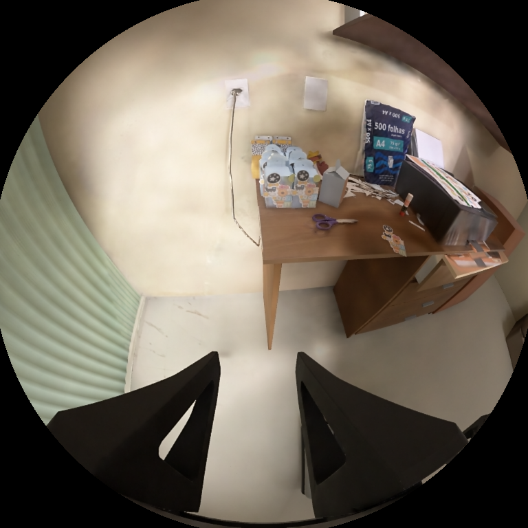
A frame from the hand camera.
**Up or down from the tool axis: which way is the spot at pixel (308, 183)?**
up

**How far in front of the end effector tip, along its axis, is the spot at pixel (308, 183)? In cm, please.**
roughly 39.1 cm

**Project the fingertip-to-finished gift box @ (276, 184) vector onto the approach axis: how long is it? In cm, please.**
roughly 39.1 cm

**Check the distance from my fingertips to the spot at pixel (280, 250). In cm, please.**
roughly 31.4 cm

